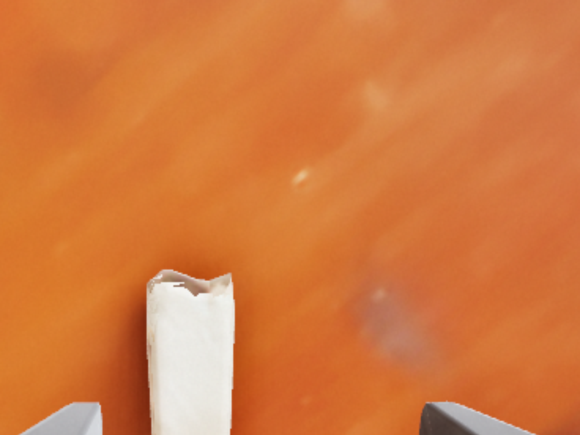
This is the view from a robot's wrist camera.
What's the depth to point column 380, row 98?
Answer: I'd estimate 4.1 inches.
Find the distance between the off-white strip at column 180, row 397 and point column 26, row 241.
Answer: Close to 1.0 inches.
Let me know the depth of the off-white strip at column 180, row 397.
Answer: Depth: 4.2 inches.
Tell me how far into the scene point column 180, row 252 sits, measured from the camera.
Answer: The camera is 4.2 inches from point column 180, row 252.
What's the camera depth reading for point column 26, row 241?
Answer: It's 4.1 inches away.
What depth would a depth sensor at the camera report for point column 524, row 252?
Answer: That's 4.4 inches.
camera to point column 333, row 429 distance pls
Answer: Somewhere near 4.6 inches.
